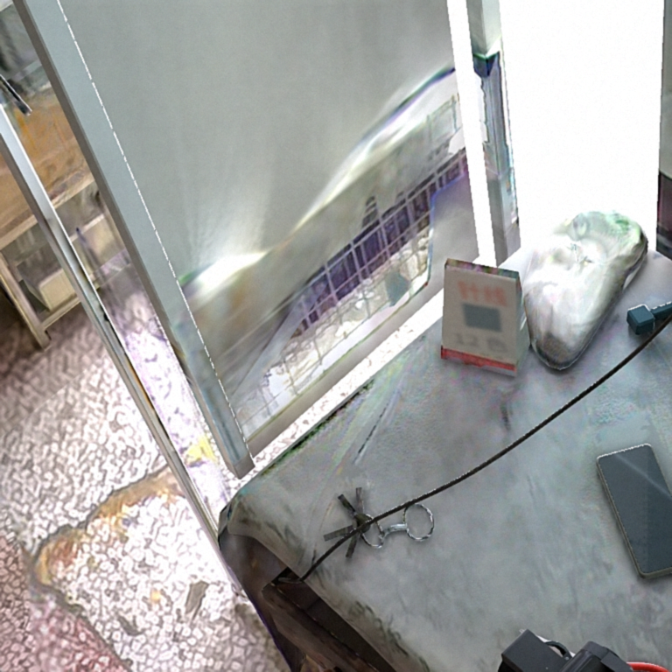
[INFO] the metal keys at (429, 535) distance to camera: 1.69 m
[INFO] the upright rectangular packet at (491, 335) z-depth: 1.79 m
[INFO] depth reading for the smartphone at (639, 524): 1.64 m
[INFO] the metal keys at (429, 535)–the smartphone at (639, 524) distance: 0.26 m
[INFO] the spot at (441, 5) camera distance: 1.65 m
